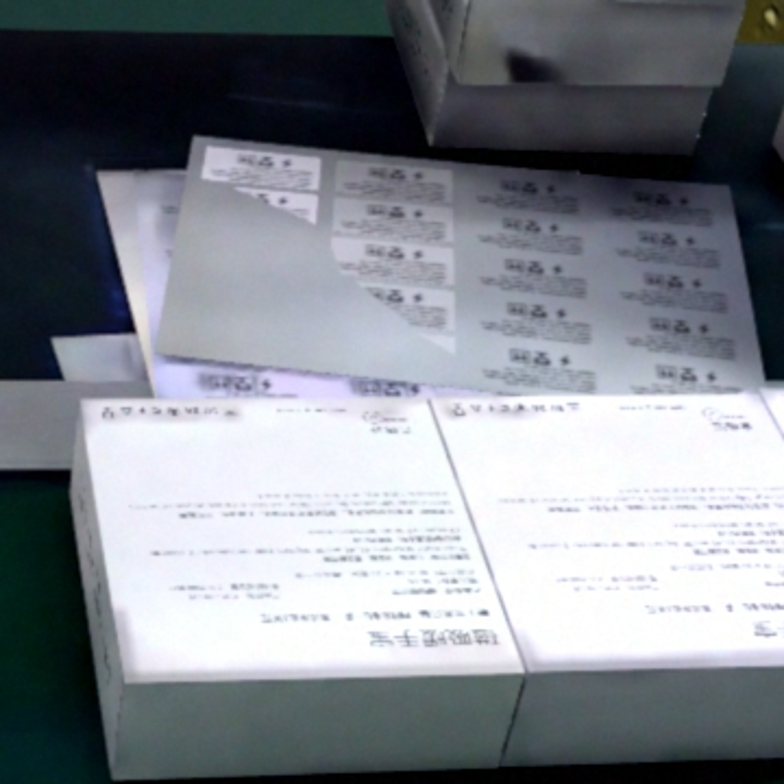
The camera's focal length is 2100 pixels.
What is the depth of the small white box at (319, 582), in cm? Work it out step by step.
Actual size ≈ 12.7 cm
Edges: (85, 590), (489, 577)
Size in pixels = √((489 - 85)² + (590 - 577)²) = 404 px
Depth = focal length × actual size / size in pixels = 2100 × 12.7 / 404 = 66.0 cm
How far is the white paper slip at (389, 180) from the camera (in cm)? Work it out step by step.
Actual size ≈ 5.1 cm
Edges: (335, 176), (452, 186)
Size in pixels = √((452 - 335)² + (186 - 176)²) = 117 px
Depth = focal length × actual size / size in pixels = 2100 × 5.1 / 117 = 91.5 cm
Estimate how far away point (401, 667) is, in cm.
62.0
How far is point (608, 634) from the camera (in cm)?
63.8
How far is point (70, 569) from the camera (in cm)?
70.3
